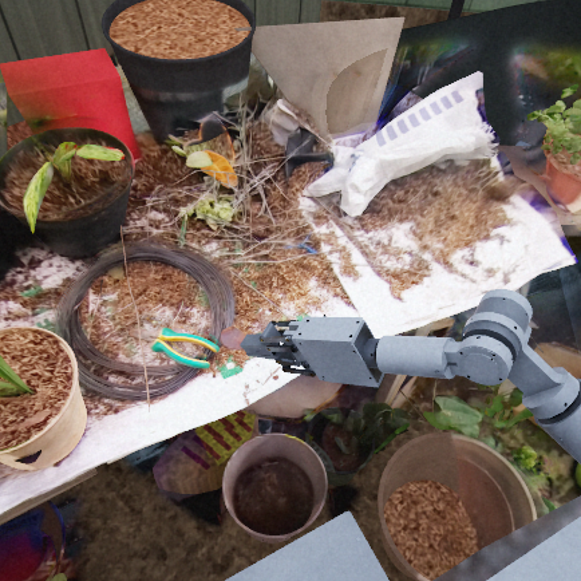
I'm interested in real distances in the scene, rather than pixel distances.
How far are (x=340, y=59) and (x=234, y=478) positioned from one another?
1.10 metres

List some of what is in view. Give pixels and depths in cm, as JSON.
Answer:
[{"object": "black plant pot", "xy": [59, 201], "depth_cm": 92.9}, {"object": "flat board", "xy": [338, 64], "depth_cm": 118.3}, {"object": "white plastic bag", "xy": [437, 131], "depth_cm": 111.4}, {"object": "tall black pot", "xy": [193, 66], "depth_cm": 101.8}]

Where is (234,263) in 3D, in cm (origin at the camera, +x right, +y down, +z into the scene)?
(-10.7, -5.3, 103.0)

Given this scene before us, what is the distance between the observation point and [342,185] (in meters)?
1.12

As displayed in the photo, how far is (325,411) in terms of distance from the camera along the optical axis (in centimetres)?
150.8

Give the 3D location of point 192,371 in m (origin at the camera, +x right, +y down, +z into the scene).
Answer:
(-0.163, 0.135, 0.879)

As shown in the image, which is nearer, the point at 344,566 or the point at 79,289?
the point at 79,289

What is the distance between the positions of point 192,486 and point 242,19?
3.924 feet

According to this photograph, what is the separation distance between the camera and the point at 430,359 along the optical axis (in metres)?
0.59

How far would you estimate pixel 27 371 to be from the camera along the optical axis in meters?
0.72

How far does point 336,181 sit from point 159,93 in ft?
1.29

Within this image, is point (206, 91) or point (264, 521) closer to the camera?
point (206, 91)

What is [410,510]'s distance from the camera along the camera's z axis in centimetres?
149.1

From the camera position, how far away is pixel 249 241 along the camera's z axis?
3.443 feet

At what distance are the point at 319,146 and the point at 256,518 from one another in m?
0.98

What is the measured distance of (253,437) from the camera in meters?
1.47

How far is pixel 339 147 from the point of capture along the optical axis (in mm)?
1156

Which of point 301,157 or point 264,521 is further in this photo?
point 264,521
